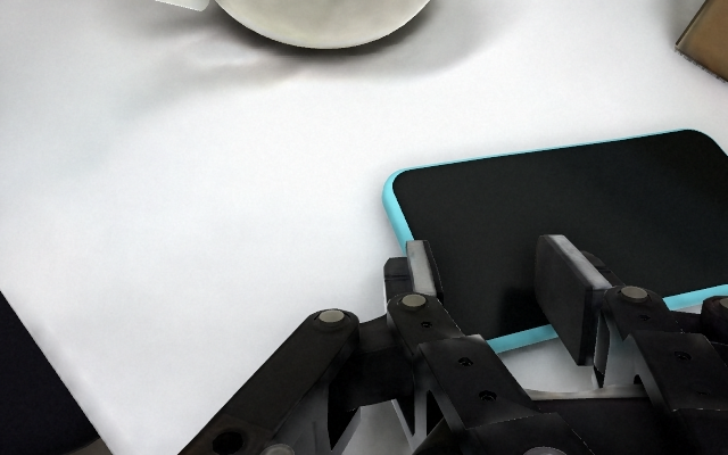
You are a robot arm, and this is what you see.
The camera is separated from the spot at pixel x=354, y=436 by 15.1 cm.
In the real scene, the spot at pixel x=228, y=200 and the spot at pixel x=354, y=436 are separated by 8.8 cm, point to point.
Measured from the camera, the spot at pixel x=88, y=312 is 16.1 cm away.
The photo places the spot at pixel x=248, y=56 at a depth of 23.2 cm.
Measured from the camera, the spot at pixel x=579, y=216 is 19.1 cm away.
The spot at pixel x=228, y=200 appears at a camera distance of 19.0 cm.
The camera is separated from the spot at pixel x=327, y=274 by 17.8 cm.
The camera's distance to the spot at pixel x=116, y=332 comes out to 15.9 cm.
